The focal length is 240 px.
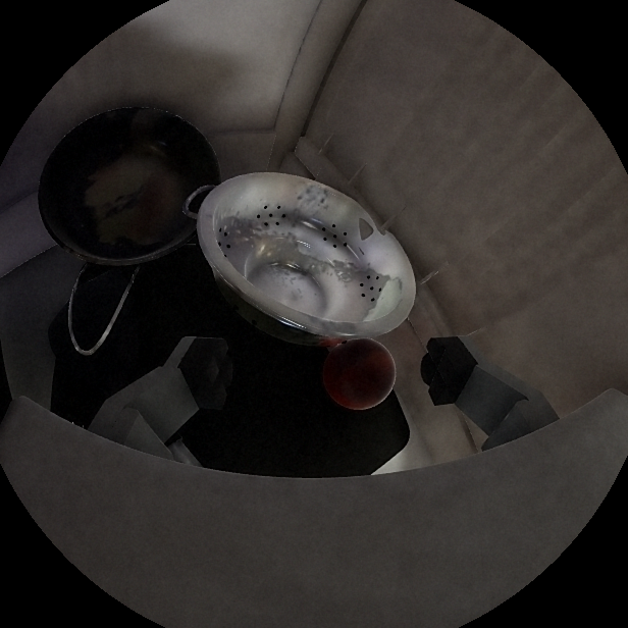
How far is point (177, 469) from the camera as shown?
0.027 m

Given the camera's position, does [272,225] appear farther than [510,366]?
Yes

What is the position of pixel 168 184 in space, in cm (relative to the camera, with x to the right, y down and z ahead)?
(-7.8, -7.0, 9.8)

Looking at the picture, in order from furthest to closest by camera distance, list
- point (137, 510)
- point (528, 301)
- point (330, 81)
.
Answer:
point (330, 81)
point (528, 301)
point (137, 510)

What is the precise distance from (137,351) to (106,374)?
2.0 centimetres

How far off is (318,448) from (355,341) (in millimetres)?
62

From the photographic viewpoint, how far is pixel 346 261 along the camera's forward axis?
0.140 metres

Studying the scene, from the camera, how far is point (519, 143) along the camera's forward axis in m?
0.050

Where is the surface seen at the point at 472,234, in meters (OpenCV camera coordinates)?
(0.071, -0.035, 0.087)

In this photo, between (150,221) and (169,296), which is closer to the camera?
(150,221)

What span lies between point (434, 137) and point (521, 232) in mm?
58

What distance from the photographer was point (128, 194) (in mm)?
82

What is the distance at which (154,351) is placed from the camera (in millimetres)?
106

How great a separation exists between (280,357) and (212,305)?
0.162 feet

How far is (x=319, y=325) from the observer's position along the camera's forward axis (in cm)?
7.0

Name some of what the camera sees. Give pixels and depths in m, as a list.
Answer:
- small frying pan [128, 154]: 0.080 m
- small colander [297, 243]: 0.137 m
- toy tomato [352, 380]: 0.102 m

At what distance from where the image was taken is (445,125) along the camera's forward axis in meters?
0.072

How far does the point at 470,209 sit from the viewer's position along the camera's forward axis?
82 millimetres
